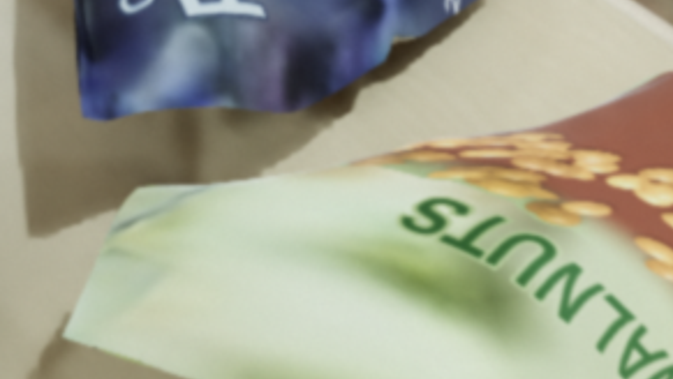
What is the depth value of the spot at (x=86, y=322)?
26.7 centimeters
How far away from the viewer does the spot at (x=269, y=188) sit?
32.9 centimeters
So is the spot at (x=10, y=70) further from the camera than 20 centimeters, would you say? Write 1 for yes and 0 for no.
1
So how far away from us is the spot at (x=3, y=213) in this picture?
45.7 centimeters
From the spot at (x=86, y=322), how far is the spot at (x=528, y=352)?
13.3 centimeters
In this image, is the spot at (x=84, y=227) over 30 centimeters away from the camera? Write 1 for yes and 0 for no.
1
Need to know if the spot at (x=355, y=165) is further from the camera than the spot at (x=528, y=352). Write 1 for yes and 0 for no.
1
